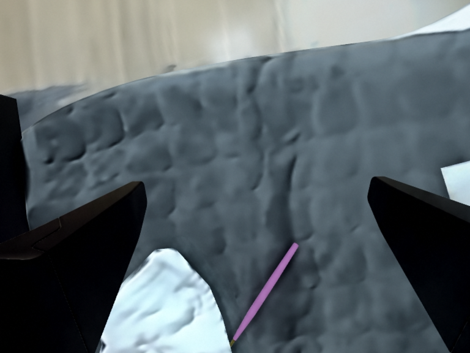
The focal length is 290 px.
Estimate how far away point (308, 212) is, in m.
0.277
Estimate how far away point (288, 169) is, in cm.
28.0
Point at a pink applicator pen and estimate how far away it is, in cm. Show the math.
Location: (274, 277)
Edge pixels: (230, 346), (296, 243)
Size in pixels = sqrt((296 - 230)^2 + (346 - 243)^2) = 122 px
Real size ≈ 12.0 cm
Depth = focal length * real size / size in pixels = 290 * 12.0 / 122 = 28.5 cm
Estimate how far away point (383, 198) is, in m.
0.101
